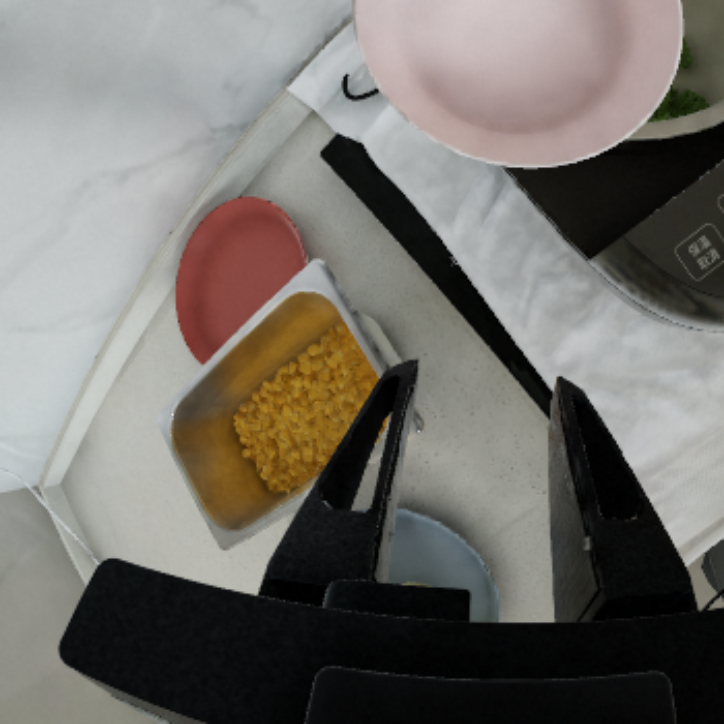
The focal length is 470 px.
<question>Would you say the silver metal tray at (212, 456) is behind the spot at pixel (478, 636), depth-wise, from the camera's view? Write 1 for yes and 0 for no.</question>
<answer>1</answer>
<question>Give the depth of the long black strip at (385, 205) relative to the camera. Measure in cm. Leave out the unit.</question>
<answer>43.9</answer>
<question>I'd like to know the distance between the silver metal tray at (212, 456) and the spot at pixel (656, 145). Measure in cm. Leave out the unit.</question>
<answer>47.6</answer>
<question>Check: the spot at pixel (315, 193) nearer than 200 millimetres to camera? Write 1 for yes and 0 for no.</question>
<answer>0</answer>
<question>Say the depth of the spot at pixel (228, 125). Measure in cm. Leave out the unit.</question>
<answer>44.8</answer>
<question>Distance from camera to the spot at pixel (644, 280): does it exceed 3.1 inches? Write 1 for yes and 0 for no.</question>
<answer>1</answer>
